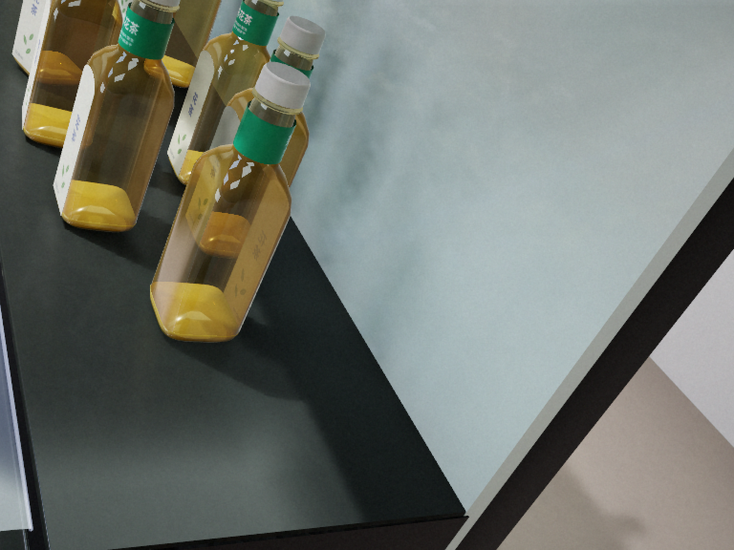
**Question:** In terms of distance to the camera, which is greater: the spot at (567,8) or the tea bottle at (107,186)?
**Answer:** the tea bottle at (107,186)

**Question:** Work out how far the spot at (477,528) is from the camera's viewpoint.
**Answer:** approx. 56.6 cm

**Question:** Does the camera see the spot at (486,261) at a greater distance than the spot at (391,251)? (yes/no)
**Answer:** no

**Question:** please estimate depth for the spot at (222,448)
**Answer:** approx. 49.3 cm

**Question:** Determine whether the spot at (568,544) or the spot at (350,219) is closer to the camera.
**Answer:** the spot at (350,219)

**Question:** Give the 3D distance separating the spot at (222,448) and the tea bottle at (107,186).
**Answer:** approx. 22.3 cm

